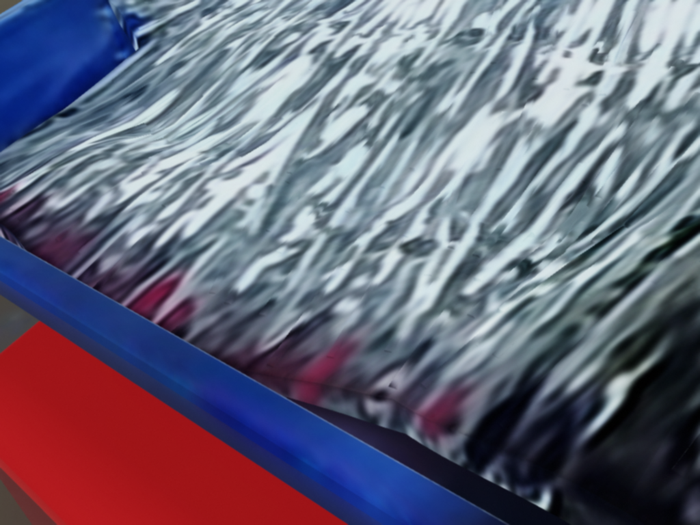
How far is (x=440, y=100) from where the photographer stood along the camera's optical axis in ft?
1.005

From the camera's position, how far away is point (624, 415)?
17.3 centimetres

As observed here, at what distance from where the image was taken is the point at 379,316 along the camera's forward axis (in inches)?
8.92

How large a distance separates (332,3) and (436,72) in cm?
10.4

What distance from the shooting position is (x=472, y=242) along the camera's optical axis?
24.6 cm

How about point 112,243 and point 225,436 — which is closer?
point 225,436

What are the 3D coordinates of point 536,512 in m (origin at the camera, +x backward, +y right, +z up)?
(-0.189, 0.045, -0.061)

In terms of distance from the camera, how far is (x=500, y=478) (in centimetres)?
19.3

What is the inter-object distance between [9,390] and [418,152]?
0.181m

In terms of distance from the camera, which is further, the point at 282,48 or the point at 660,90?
the point at 282,48

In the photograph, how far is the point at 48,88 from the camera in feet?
1.314

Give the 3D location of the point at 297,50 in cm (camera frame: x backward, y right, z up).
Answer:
(-35.6, -2.4, 9.7)

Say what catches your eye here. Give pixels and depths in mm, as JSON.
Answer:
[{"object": "shiny strips", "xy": [361, 137], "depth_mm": 313}, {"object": "blue crate", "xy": [399, 471], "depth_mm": 139}]

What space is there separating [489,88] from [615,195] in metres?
0.077

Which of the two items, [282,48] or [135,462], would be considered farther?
[282,48]

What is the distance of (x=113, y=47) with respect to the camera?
16.59 inches

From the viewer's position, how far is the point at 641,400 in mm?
174

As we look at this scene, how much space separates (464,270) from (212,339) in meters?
0.084
